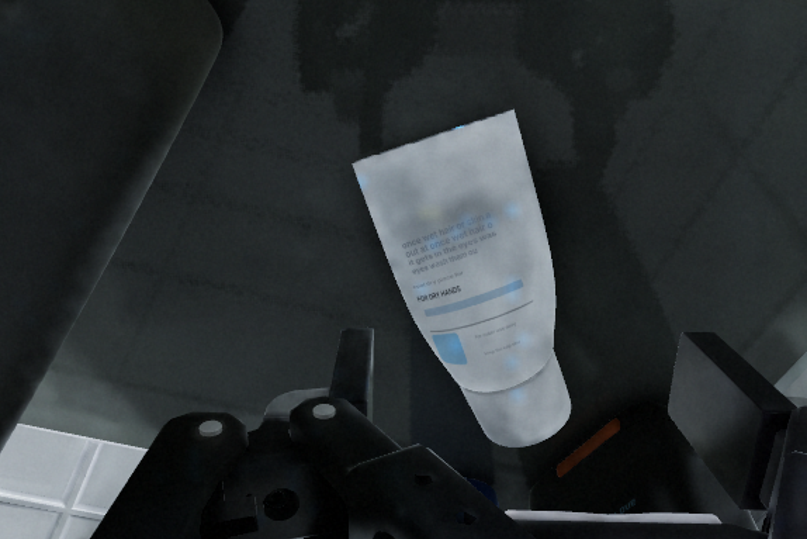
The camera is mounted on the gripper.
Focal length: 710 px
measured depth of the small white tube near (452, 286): 19 cm
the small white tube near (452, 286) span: 7 cm
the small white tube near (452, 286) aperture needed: 4 cm
